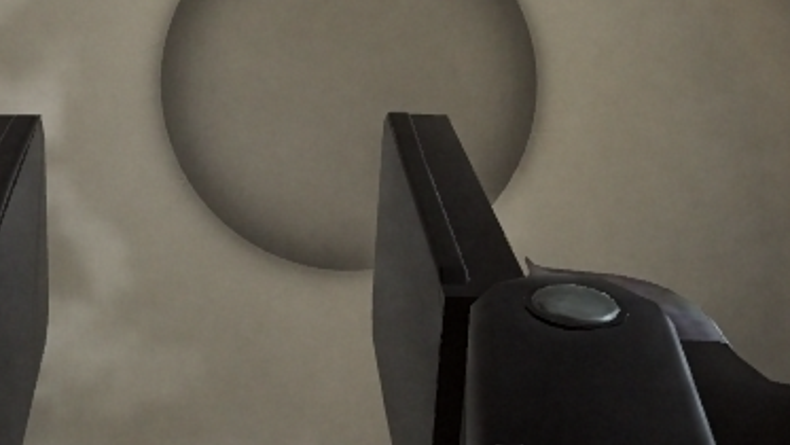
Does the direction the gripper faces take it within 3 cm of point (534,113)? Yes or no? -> No.
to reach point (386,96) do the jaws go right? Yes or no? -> Yes.
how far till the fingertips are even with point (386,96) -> 9.7 cm.
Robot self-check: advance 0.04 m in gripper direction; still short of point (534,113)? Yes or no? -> Yes.
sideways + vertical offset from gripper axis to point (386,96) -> Right 2.8 cm, down 2.2 cm.
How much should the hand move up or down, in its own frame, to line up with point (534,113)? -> Down 2.4 cm.
